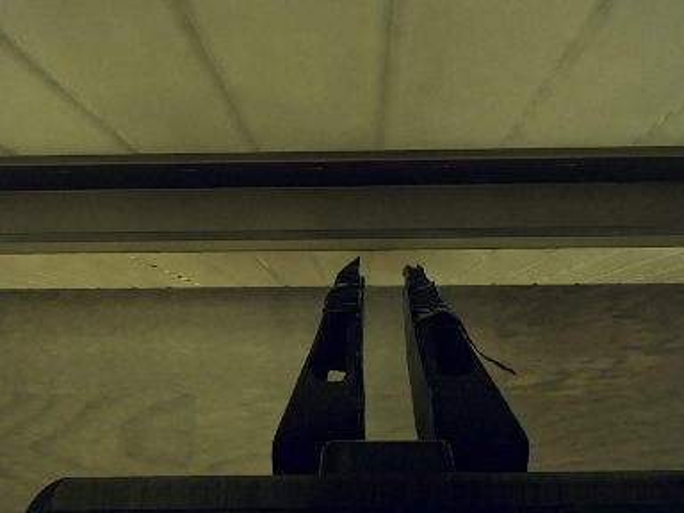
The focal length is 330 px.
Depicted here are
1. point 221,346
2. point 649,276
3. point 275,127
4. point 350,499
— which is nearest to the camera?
point 350,499

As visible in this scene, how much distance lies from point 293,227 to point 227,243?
0.02m

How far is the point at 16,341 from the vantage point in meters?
0.36

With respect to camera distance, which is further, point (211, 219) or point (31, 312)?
point (31, 312)

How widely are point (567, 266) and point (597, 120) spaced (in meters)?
0.13

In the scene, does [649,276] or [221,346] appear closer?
[649,276]

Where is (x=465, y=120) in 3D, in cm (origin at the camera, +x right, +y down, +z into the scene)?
(2.5, -2.7, 6.3)

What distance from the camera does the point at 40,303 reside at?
14.60 inches

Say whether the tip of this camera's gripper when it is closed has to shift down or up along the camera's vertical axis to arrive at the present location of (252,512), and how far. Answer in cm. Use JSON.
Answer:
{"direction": "down", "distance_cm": 2.8}

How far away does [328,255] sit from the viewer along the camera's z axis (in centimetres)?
15.4

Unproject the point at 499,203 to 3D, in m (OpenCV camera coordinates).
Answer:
(0.041, -0.014, 0.083)

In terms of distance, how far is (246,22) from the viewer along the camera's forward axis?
0.05 m

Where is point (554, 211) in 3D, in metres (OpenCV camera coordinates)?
(0.055, -0.012, 0.081)

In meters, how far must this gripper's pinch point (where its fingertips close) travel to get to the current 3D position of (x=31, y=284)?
0.24

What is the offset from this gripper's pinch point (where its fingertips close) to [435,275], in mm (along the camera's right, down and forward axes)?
(41, 6, 68)

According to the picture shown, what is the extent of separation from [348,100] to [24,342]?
1.526 feet

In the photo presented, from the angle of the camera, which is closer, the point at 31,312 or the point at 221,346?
the point at 221,346

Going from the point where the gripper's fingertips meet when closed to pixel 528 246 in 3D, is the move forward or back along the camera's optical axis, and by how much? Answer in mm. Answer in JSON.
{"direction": "back", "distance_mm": 51}

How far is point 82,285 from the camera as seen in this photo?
22.6 centimetres

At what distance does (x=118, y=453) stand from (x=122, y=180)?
0.35 meters

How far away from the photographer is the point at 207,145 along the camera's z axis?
7.3 centimetres

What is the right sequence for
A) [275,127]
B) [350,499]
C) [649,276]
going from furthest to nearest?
[649,276], [275,127], [350,499]

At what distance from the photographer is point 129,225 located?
0.287 ft

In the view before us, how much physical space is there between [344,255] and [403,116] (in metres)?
0.10

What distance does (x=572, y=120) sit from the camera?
0.06 metres

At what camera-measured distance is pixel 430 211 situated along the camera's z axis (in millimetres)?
83
